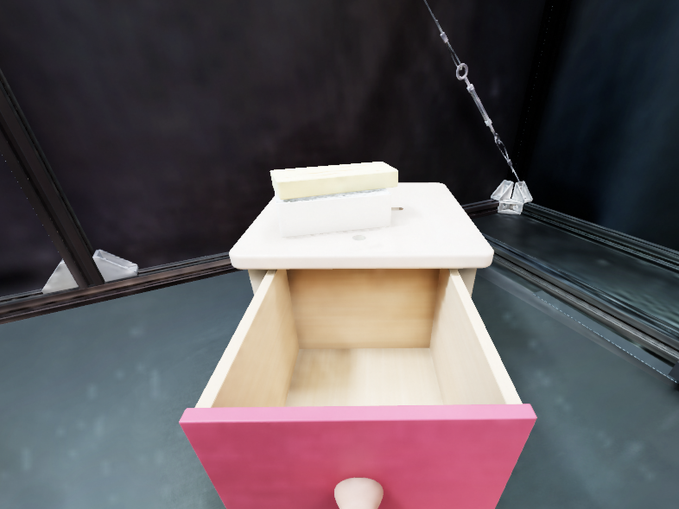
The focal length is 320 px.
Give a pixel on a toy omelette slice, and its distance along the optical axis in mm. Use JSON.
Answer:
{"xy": [351, 177], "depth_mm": 195}

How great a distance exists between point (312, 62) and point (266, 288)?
11.43 inches

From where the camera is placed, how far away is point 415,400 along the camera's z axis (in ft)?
0.629

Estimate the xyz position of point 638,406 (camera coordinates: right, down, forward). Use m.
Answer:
(0.208, 0.106, 0.189)

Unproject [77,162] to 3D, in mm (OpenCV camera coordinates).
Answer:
(-233, -79, 325)

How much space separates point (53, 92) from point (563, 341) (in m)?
0.476

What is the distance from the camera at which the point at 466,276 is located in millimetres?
184

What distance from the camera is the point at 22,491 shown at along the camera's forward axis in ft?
0.598

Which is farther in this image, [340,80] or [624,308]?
[340,80]

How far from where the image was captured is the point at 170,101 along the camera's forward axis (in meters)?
0.333

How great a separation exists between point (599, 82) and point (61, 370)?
654 mm

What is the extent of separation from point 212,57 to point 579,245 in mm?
487

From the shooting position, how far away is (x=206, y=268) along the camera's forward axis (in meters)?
0.380

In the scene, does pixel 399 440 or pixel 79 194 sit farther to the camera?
pixel 79 194

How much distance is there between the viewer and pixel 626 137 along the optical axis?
390mm

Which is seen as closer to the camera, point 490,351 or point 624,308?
point 490,351

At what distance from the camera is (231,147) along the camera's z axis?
36.7 cm

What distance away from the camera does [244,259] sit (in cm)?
18.2
